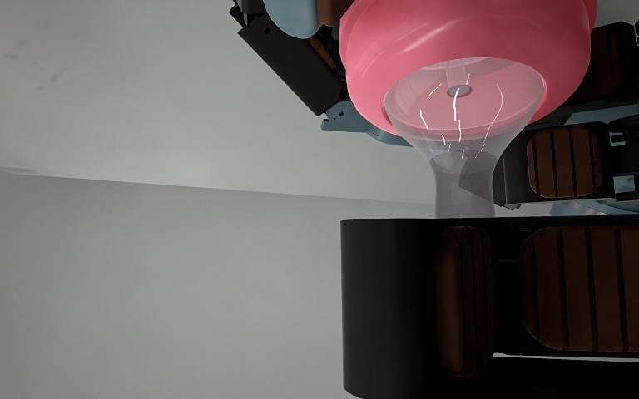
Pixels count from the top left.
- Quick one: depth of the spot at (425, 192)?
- Roughly 26.9 inches.
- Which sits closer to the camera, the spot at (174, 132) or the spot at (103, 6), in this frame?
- The spot at (103, 6).
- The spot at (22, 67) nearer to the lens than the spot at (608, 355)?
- no
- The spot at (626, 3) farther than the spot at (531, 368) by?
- 8.8 inches.
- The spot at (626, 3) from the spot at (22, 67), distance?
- My estimate is 20.5 inches.
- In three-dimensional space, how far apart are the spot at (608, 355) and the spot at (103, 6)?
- Roughly 15.1 inches.
